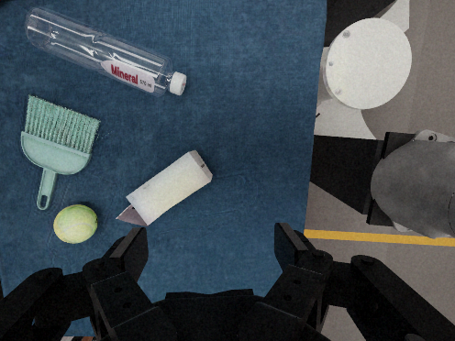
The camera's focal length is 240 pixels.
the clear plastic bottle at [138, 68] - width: 6.0 cm
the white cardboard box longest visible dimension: 16.6 cm
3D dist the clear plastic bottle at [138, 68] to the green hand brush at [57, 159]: 22.9 cm
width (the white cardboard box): 5.7 cm
